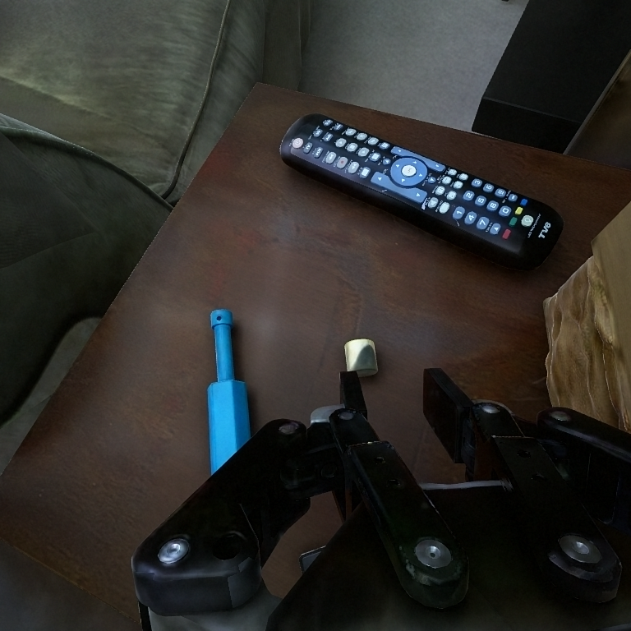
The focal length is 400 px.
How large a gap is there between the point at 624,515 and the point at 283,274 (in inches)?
8.86

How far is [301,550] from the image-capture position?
21.8 centimetres

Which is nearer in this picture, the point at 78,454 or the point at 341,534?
the point at 341,534

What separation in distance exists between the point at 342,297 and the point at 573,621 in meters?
0.222

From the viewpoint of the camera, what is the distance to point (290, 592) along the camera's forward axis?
7.1 centimetres

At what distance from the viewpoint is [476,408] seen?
12.5 cm

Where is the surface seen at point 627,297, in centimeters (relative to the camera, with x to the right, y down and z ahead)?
(13.4, -0.8, 17.1)

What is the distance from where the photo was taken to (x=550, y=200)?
11.51 inches

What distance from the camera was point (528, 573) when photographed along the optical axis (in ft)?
0.231

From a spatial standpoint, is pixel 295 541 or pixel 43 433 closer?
pixel 295 541

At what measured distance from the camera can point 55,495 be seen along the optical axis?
0.238m

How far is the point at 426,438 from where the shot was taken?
0.235 meters

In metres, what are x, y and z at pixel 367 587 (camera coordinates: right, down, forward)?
(0.009, 0.047, 0.069)

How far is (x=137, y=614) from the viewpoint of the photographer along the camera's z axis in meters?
0.212

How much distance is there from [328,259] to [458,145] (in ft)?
0.476

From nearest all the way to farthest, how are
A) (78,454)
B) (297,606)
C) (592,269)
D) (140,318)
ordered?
1. (297,606)
2. (592,269)
3. (78,454)
4. (140,318)

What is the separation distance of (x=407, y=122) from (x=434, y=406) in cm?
26.6
